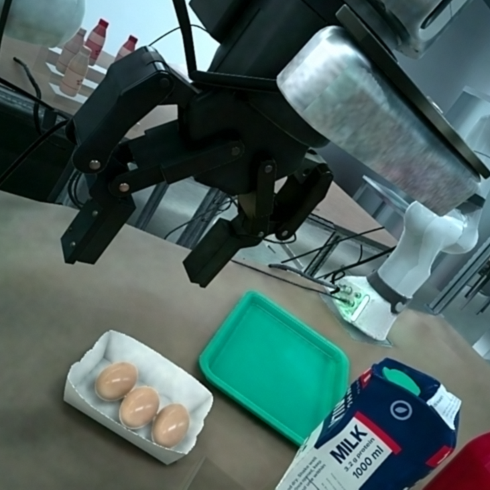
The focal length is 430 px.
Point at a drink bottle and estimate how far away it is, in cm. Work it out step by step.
Pixel: (79, 73)
Opposite edges: (66, 94), (86, 46)
Size in pixels = √((86 − 66)² + (94 − 46)²) = 52 px
Real size ≈ 15.3 cm
Depth = focal length × real size ÷ size in pixels = 430 × 15.3 ÷ 52 = 126.5 cm
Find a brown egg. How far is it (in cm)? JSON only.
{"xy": [115, 374], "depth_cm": 51.5}
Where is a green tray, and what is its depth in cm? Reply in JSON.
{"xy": [288, 388], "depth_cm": 75.2}
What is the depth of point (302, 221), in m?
0.29
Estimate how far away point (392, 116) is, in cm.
14.1
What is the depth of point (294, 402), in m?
0.73
